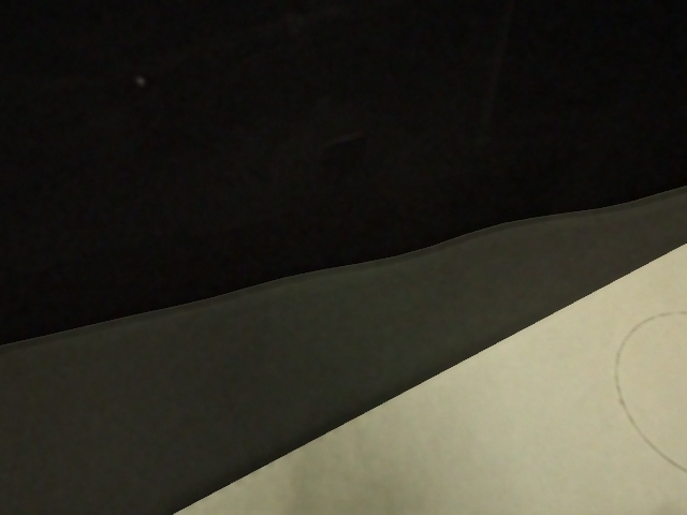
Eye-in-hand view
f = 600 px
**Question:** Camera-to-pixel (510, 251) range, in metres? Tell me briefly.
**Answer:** 0.237 m from the camera.

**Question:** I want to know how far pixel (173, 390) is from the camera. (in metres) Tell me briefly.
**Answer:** 0.210 m, roughly.

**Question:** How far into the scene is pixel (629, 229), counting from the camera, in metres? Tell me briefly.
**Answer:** Depth: 0.247 m.

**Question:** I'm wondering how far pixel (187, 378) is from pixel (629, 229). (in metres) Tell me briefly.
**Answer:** Looks like 0.184 m.

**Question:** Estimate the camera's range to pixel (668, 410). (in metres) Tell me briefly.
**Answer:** Approximately 0.202 m.

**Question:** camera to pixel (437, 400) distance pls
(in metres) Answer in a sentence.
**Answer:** The camera is 0.204 m from pixel (437, 400).

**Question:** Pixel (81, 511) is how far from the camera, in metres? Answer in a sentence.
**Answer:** Pixel (81, 511) sits about 0.191 m away.

